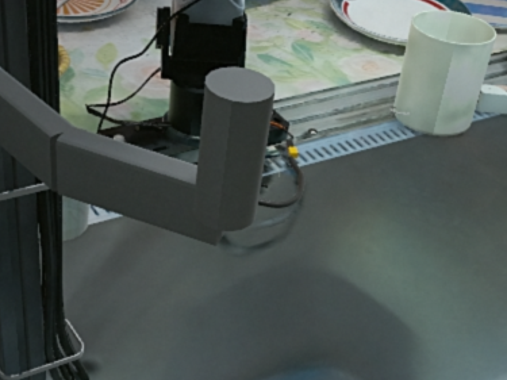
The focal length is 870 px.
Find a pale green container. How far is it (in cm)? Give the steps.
Location: (437, 48)
Edge pixels: (427, 133), (457, 12)
Span in the image = √((457 - 427)² + (133 - 12)²) = 125 px
True span ≈ 14.4 cm
Distance = focal length × true span / span in the image = 870 × 14.4 / 125 = 100.2 cm
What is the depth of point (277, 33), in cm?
114.9
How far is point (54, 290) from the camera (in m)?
0.56
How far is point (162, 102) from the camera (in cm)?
97.9
